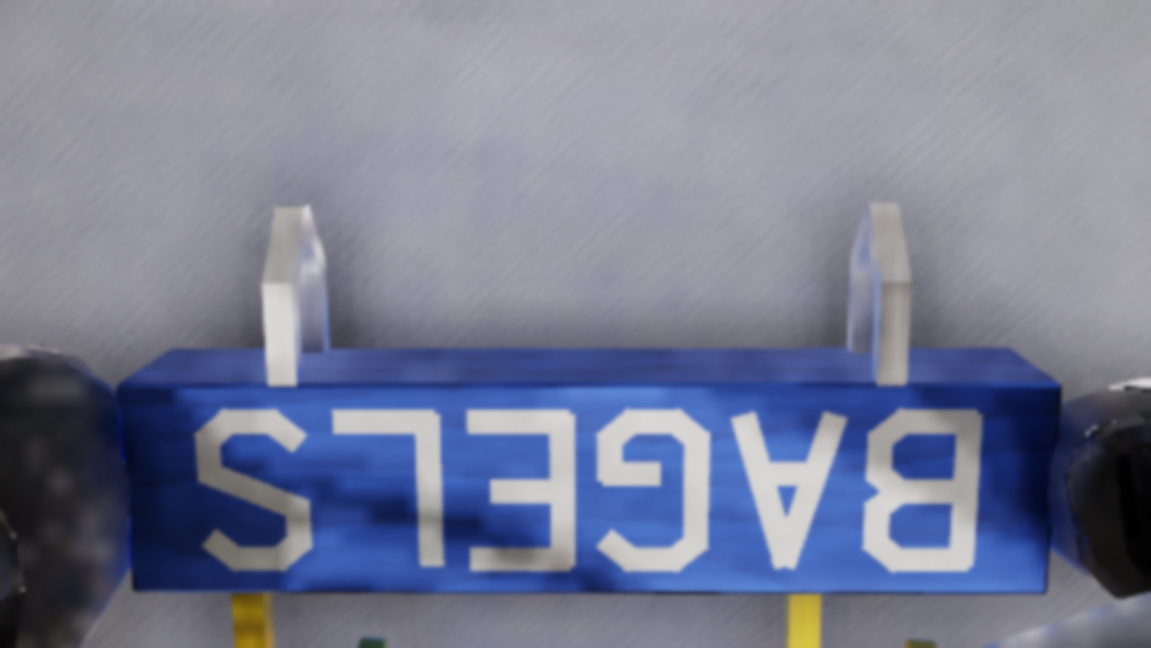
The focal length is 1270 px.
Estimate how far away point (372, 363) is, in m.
0.12
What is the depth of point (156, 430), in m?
0.11
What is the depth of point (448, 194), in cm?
13.8
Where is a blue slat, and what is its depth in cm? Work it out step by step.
Location: (259, 491)
Edges: (119, 428), (1058, 424)
Apparent size = √((1058 − 119)² + (428 − 424)²) = 939 px
Real size ≈ 8.4 cm
Depth = focal length × real size / apparent size = 1270 × 8.4 / 939 = 11.4 cm
